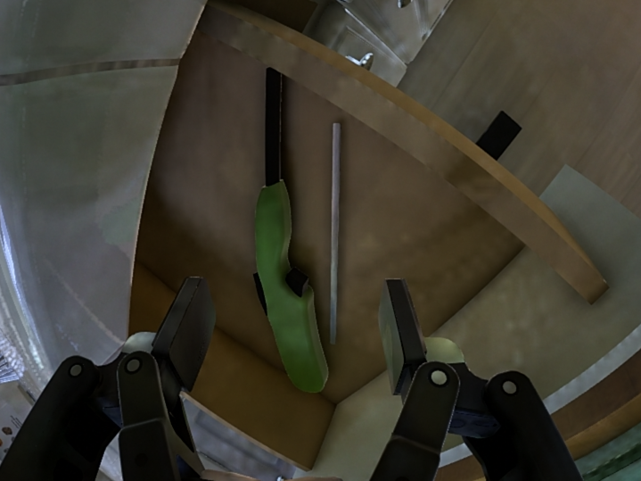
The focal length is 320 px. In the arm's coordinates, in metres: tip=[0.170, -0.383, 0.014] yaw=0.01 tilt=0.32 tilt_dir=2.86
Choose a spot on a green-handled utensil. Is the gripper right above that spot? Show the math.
Green-handled utensil: pixel (272, 215)
Spot straight below the gripper: (353, 201)
Gap right in the image ~ -0.048 m
Gap up in the image ~ -0.008 m
Image right, in the arm's axes = (cos(yaw), sin(yaw)) = (cos(0.01), sin(0.01)) = (1.000, 0.010)
Image up, in the arm's axes = (-sin(yaw), cos(yaw)) = (-0.010, 1.000)
Move = gap right * image right + gap up * image up = -0.048 * (1.000, 0.010) + (-0.008) * (-0.010, 1.000) = (-0.048, -0.008) m
Goal = tip + move = (0.170, -0.383) + (-0.048, -0.008) = (0.122, -0.391) m
Length of the move = sqrt((-0.048)**2 + (-0.008)**2) = 0.049 m
Lined up (within 0.02 m)? 0.049 >= 0.02, so no
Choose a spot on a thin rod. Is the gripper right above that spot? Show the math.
Thin rod: pixel (334, 279)
Spot straight below the gripper: (353, 201)
Gap right in the image ~ -0.011 m
Gap up in the image ~ -0.058 m
Image right, in the arm's axes = (cos(yaw), sin(yaw)) = (cos(0.01), sin(0.01)) = (1.000, 0.010)
Image up, in the arm's axes = (-sin(yaw), cos(yaw)) = (-0.010, 1.000)
Move = gap right * image right + gap up * image up = -0.011 * (1.000, 0.010) + (-0.058) * (-0.010, 1.000) = (-0.010, -0.058) m
Goal = tip + move = (0.170, -0.383) + (-0.010, -0.058) = (0.160, -0.441) m
Length of the move = sqrt((-0.010)**2 + (-0.058)**2) = 0.059 m
Lined up (within 0.02 m)? 0.059 >= 0.02, so no
